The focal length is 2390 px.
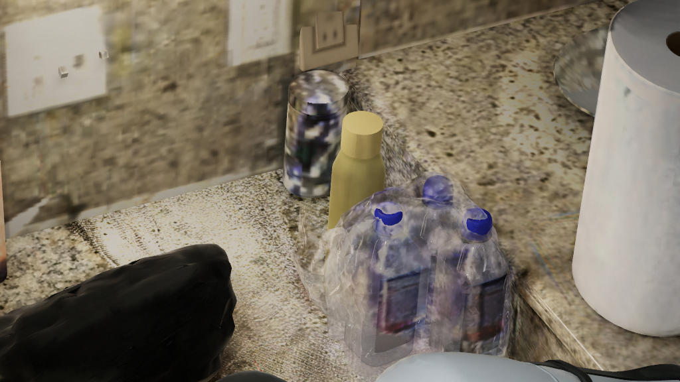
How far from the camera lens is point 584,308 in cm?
238.6

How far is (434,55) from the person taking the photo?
2.740 meters

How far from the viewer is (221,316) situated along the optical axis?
2.364m

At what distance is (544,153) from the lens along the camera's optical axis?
2.596 meters

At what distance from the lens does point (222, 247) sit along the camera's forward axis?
8.607 ft

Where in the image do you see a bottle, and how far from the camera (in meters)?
(478, 225), 2.383 meters

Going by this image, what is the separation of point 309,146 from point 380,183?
216 mm

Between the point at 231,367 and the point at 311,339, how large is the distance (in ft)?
0.315

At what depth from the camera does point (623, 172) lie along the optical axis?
2269 mm

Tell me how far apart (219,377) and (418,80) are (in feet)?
1.484

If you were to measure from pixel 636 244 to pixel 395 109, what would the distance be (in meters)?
0.439

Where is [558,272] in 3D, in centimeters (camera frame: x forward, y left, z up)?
(243.1, -22.2, -8.3)

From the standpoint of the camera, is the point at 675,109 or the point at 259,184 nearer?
the point at 675,109

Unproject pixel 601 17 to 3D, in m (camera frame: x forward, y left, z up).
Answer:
(2.825, -0.309, 0.205)

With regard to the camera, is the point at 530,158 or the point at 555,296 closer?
the point at 555,296

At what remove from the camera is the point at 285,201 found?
2697 millimetres

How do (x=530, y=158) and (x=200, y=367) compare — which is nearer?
(x=200, y=367)

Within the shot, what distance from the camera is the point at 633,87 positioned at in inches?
87.28
